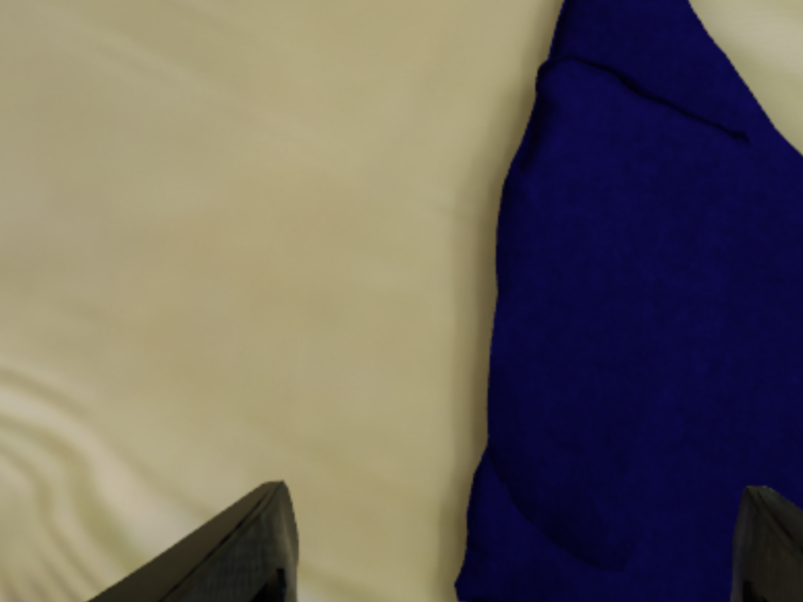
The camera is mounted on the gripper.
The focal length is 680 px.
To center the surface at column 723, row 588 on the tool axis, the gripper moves 4.5 centimetres right and 4.1 centimetres down.
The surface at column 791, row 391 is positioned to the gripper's right.
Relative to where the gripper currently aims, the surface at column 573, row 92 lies 1.4 centimetres right and 4.4 centimetres up.
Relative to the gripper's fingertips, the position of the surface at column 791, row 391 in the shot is higher.
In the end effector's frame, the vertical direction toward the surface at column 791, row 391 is down.
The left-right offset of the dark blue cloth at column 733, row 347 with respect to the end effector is 4.9 centimetres right.
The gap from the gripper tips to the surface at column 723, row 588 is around 6.6 centimetres.
